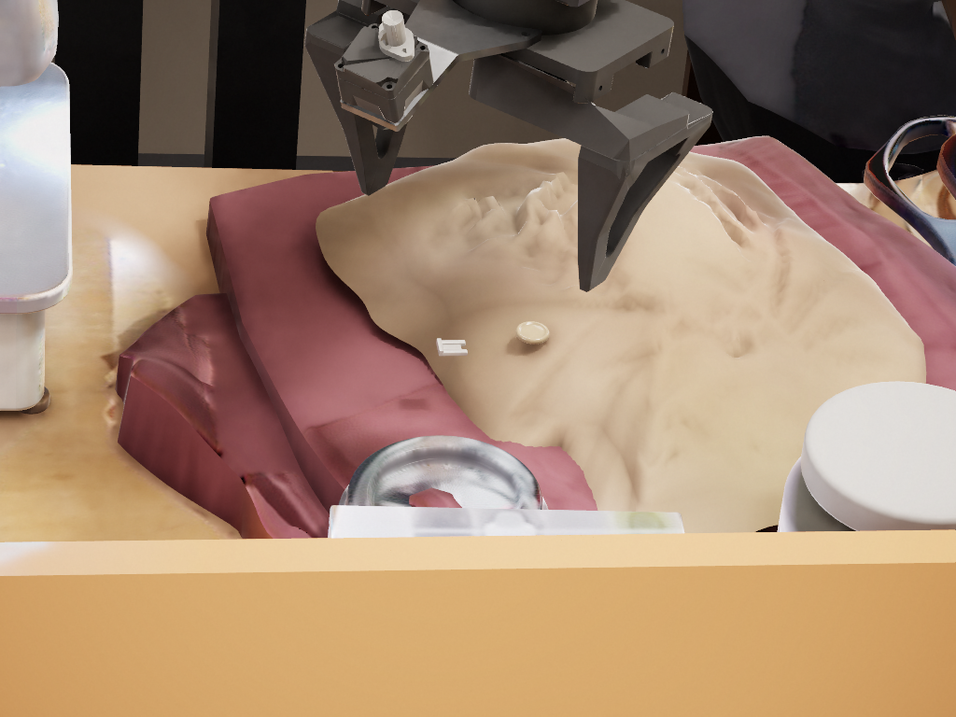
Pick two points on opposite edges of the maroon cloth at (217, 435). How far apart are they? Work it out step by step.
Physical size ≈ 6.0 cm
Endpoints: (146, 469), (275, 409)
Size in the image = √((275 − 146)² + (469 − 409)²) = 142 px
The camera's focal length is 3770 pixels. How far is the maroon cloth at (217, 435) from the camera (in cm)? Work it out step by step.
Depth = focal length × physical size / size in the image = 3770 × 6.0 / 142 = 159.3 cm
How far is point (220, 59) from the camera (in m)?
2.20
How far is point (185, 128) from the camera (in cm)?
312.7
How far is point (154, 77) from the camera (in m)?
3.19
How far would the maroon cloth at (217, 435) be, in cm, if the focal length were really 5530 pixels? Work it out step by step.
Depth = focal length × physical size / size in the image = 5530 × 6.0 / 142 = 233.7 cm
